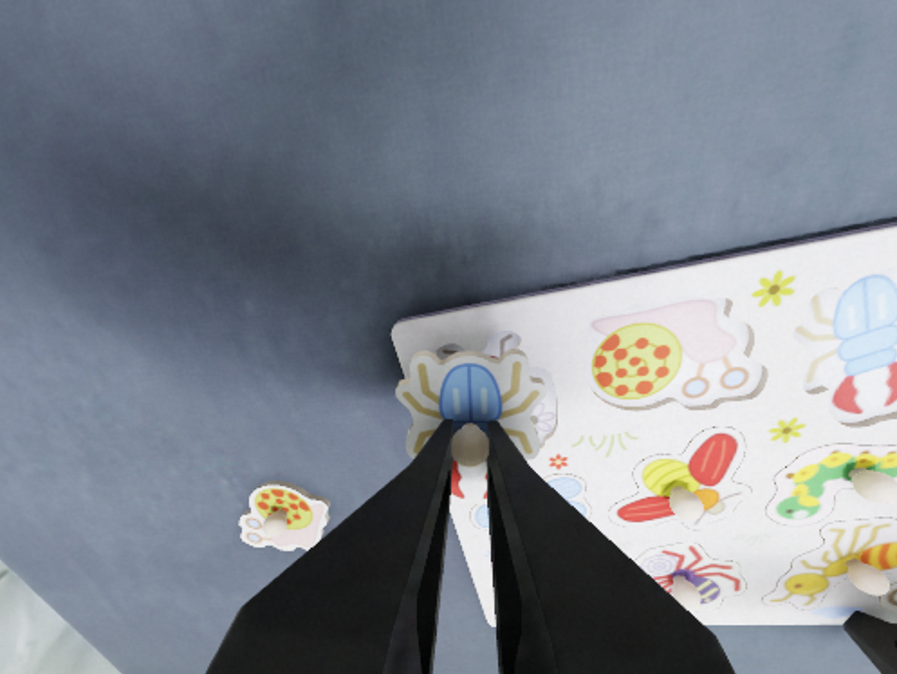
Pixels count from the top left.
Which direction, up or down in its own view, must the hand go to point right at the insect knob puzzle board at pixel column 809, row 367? Up.
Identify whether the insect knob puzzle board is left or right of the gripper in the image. Right!
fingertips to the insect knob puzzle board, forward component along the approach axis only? Approximately 1.2 in.
